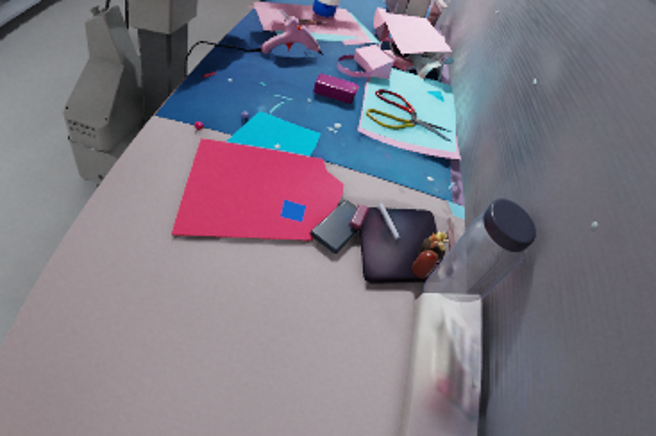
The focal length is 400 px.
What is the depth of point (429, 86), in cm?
91.3
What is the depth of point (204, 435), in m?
0.393
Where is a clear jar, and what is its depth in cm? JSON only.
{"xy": [453, 277], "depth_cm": 47.5}
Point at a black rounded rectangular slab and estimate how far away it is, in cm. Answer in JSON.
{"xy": [386, 261], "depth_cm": 55.8}
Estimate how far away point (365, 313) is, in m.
0.519
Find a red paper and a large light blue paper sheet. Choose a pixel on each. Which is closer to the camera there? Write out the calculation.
Red paper: pixel (222, 192), depth ≈ 58.7 cm
Large light blue paper sheet: pixel (415, 92), depth ≈ 87.9 cm
Comparison: 58.7 < 87.9
Answer: red paper
